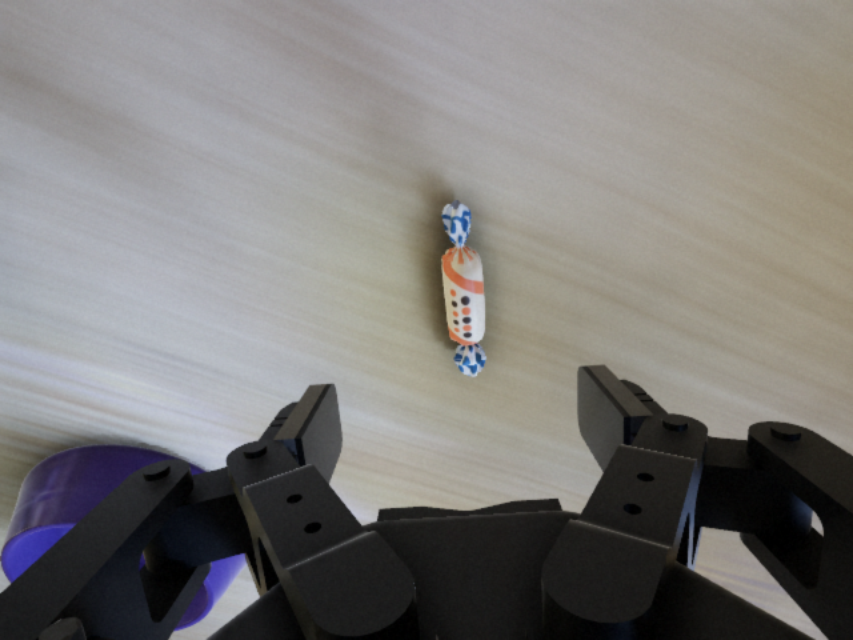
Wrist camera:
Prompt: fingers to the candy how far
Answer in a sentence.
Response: That's about 4.9cm.

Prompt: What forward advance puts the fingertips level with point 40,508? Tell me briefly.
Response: Still 5.2cm.

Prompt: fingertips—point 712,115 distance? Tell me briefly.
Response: 12.1cm from the fingertips.

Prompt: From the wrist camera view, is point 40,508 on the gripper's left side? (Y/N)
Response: Y.

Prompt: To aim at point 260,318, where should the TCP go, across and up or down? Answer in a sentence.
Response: Translate 7.7cm left and 1.3cm up.

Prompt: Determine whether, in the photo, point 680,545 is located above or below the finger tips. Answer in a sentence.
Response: In the photo, point 680,545 is below the finger tips.

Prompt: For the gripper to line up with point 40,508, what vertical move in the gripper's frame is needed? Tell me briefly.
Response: Looks like 7.5cm down.

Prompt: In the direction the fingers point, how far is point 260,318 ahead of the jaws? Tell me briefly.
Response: About 5.3cm, forward only.

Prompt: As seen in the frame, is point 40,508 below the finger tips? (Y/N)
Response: Y.

